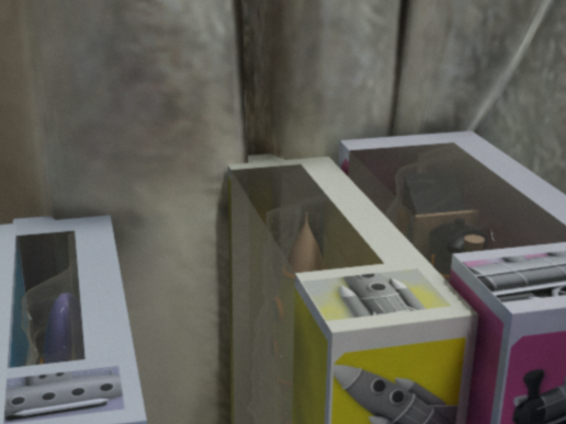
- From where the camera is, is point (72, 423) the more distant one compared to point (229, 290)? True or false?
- false
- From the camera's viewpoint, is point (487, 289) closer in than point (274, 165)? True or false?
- true
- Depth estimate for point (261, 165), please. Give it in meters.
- approximately 0.377 m
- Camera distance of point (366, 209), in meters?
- approximately 0.334 m
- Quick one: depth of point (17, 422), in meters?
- approximately 0.239 m
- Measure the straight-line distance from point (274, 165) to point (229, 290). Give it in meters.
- approximately 0.063 m
